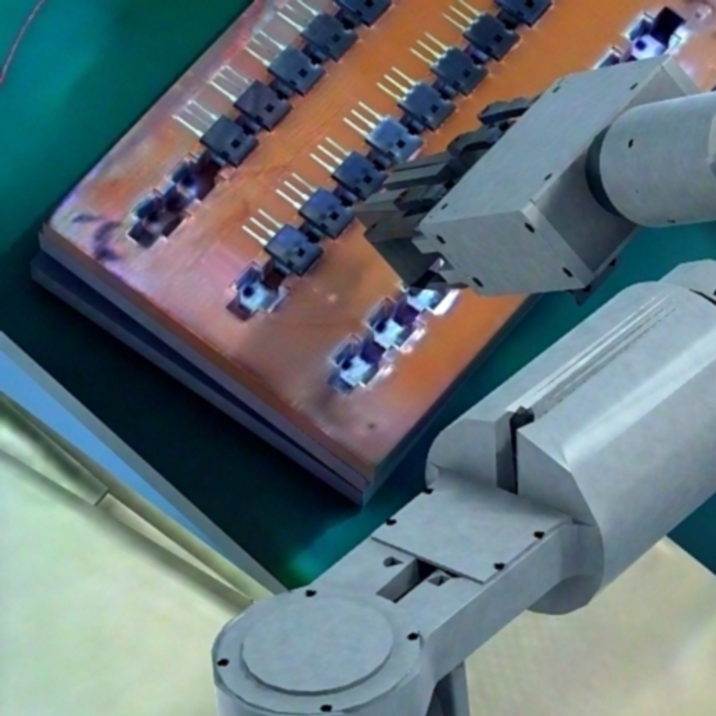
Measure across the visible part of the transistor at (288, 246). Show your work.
Real span ~ 3.6 cm
Edges: (250, 217), (312, 264)
Apparent span = sqrt((312 - 250)**2 + (264 - 217)**2) = 78 px
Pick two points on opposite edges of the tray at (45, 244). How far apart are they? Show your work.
Real span ~ 18.9 cm
Edges: (38, 235), (367, 490)
Apparent span = sqrt((367 - 38)**2 + (490 - 235)**2) = 416 px
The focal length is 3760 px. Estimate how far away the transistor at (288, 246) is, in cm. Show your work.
Depth = focal length * real span / apparent span = 3760 * 3.6 / 78 = 173.5 cm
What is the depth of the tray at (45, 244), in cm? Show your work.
Depth = focal length * real span / apparent span = 3760 * 18.9 / 416 = 170.8 cm
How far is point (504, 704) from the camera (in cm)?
139.9
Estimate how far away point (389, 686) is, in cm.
110.3
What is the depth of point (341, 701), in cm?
109.9
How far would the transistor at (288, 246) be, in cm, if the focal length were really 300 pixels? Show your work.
Depth = focal length * real span / apparent span = 300 * 3.6 / 78 = 13.8 cm
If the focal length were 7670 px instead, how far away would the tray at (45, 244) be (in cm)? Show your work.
Depth = focal length * real span / apparent span = 7670 * 18.9 / 416 = 348.5 cm
